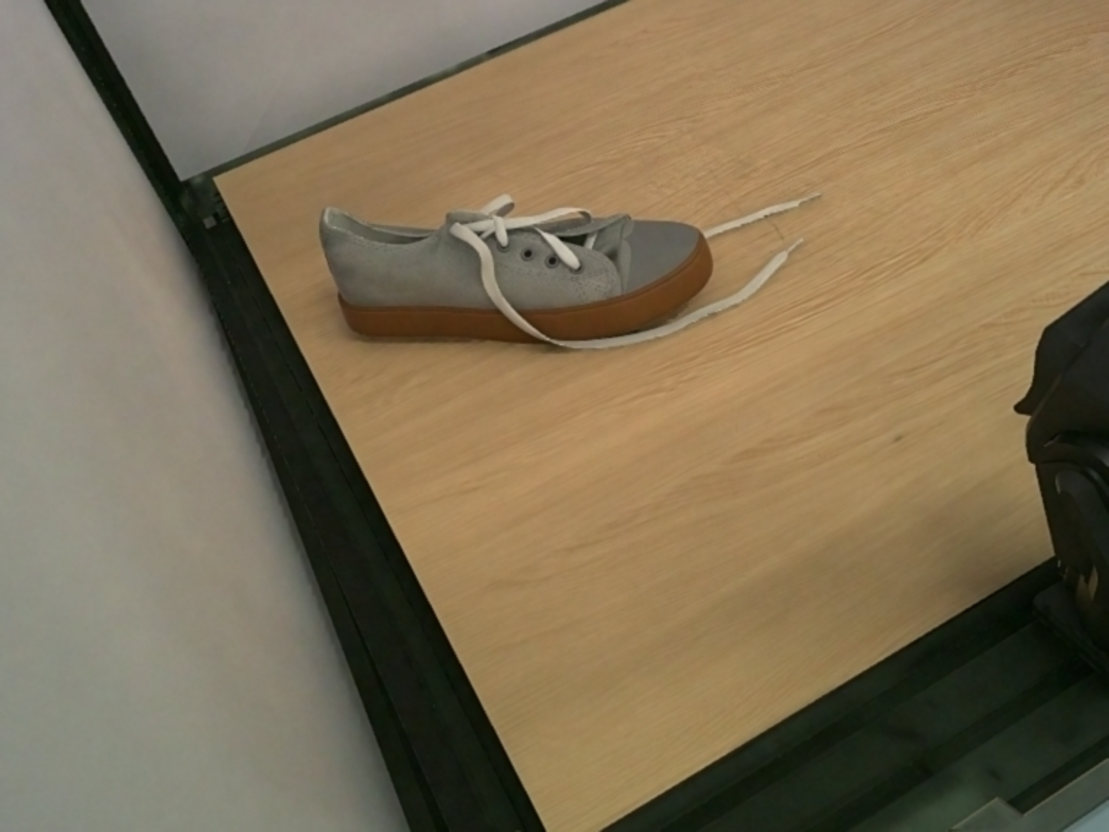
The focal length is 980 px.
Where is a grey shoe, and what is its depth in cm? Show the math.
Pixel: (546, 266)
Edge pixels: (332, 275), (710, 277)
Apparent size = sqrt((710 - 332)^2 + (277 - 275)^2) = 378 px
Physical size: about 24.4 cm
Depth = focal length * physical size / apparent size = 980 * 24.4 / 378 = 63.3 cm
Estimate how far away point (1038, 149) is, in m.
0.66
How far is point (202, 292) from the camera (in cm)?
84.2
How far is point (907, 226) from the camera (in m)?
0.63
